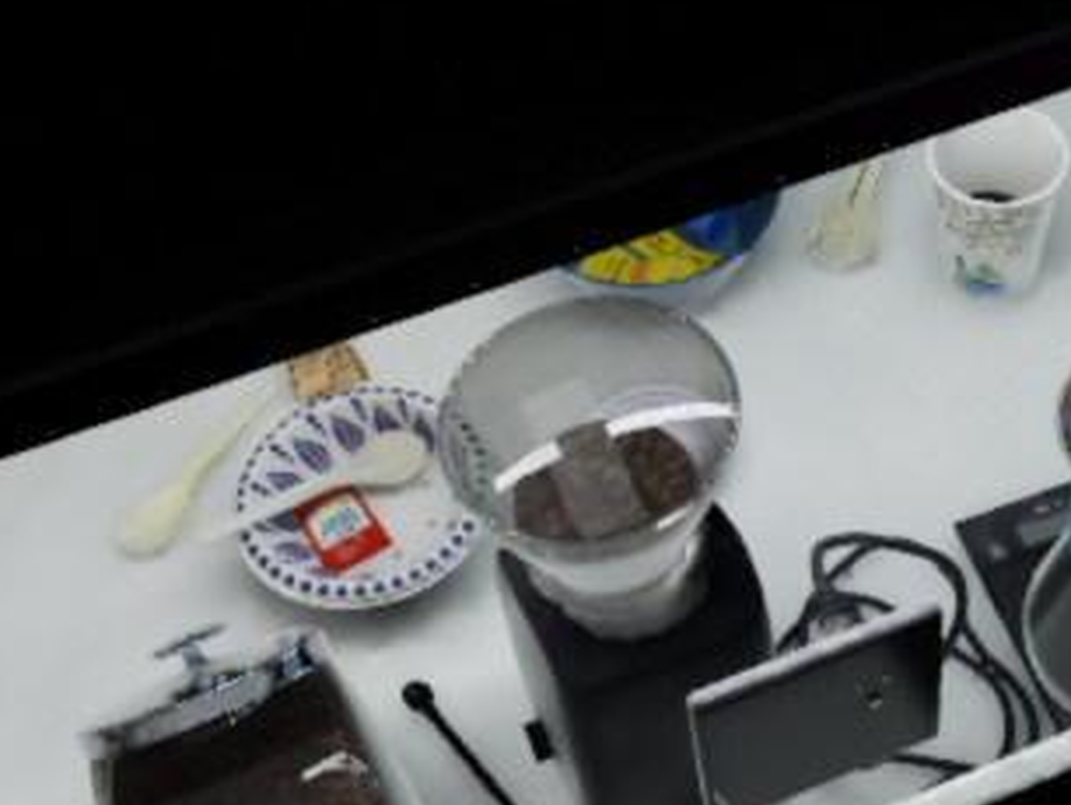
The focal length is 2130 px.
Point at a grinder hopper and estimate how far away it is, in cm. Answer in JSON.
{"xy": [649, 404], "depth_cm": 93.8}
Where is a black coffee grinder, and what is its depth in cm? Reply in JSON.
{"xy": [607, 607], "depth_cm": 100.6}
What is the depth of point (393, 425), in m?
1.31
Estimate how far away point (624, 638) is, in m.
1.02
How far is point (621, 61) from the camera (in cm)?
58.9
